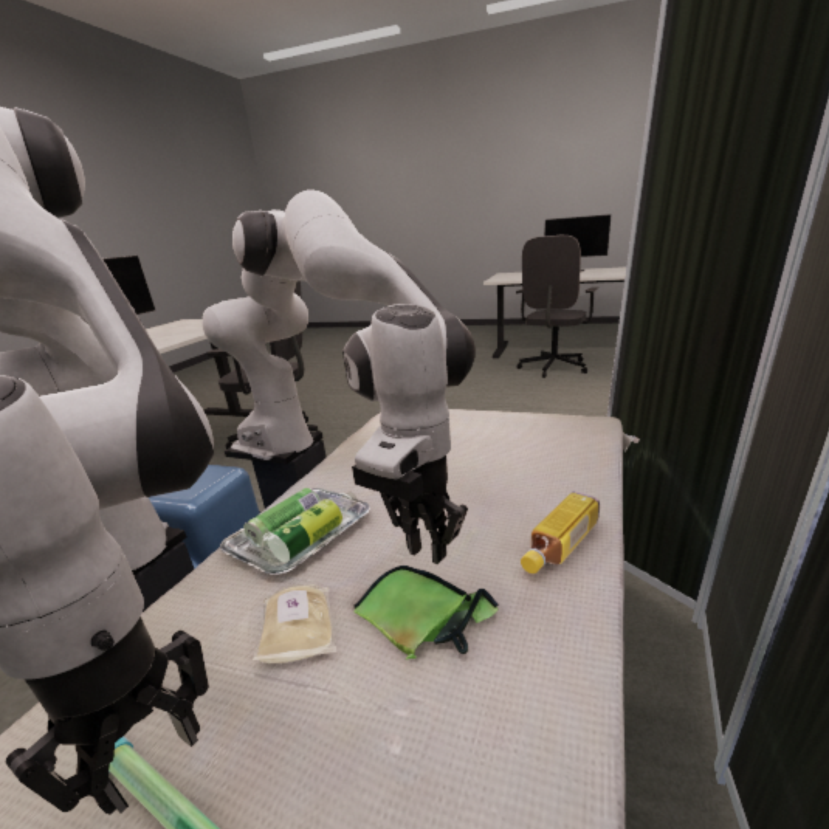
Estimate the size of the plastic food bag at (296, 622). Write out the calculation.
True span: about 9.9 cm
Edges: (260, 627), (331, 618)
Span in pixels = sqrt((331 - 260)^2 + (627 - 618)^2) = 72 px
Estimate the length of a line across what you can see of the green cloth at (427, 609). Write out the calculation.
True span: about 12.3 cm
Edges: (394, 646), (450, 584)
Span in pixels = sqrt((450 - 394)^2 + (646 - 584)^2) = 84 px
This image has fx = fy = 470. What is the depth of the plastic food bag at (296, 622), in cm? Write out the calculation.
Depth = focal length * true span / span in pixels = 470 * 9.9 / 72 = 64.6 cm
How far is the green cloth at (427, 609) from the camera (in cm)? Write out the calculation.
Depth = focal length * true span / span in pixels = 470 * 12.3 / 84 = 68.8 cm
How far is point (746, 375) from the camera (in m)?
1.23
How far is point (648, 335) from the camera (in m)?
1.43
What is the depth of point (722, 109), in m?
1.10
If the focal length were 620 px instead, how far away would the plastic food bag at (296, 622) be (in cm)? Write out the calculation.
Depth = focal length * true span / span in pixels = 620 * 9.9 / 72 = 85.2 cm
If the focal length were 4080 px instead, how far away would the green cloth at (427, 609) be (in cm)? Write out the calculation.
Depth = focal length * true span / span in pixels = 4080 * 12.3 / 84 = 597.4 cm
